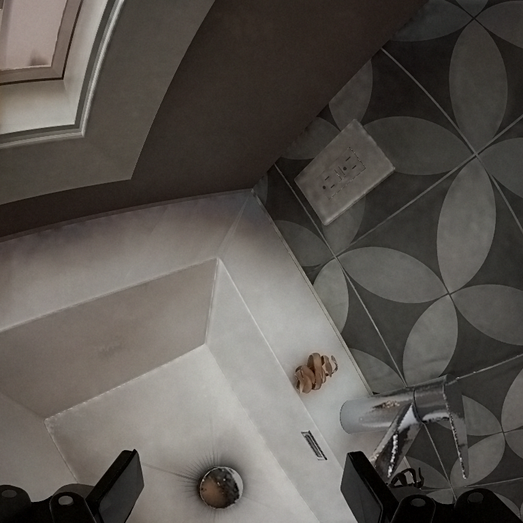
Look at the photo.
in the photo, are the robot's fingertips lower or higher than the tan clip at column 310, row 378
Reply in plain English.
The robot's fingertips are lower in the photo.
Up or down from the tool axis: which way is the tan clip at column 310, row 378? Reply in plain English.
In the gripper's own frame, pointing straight at the tan clip at column 310, row 378 requires the gripper to move down.
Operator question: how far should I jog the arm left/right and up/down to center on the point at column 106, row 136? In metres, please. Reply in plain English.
It needs 0.110 m to the left and 0.194 m up.
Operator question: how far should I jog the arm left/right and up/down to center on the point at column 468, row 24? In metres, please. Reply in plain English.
It needs 0.234 m to the right and 0.340 m up.
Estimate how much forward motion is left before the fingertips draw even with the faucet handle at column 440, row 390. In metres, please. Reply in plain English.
About 0.135 m.
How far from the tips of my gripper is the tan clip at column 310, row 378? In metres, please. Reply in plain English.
0.225 m, roughly.
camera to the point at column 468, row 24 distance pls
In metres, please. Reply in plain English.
The depth is 0.175 m.
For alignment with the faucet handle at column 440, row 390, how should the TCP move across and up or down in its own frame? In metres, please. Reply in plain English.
To center the faucet handle at column 440, row 390 on the tool axis, the gripper moves 0.203 m to the right and 0.036 m down.
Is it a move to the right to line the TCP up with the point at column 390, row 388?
yep
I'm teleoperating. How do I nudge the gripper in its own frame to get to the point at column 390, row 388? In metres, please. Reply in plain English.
The TCP reaches the point at column 390, row 388 after a tool-frame translation of 0.210 m to the right, 0.076 m down and 0.266 m forward.
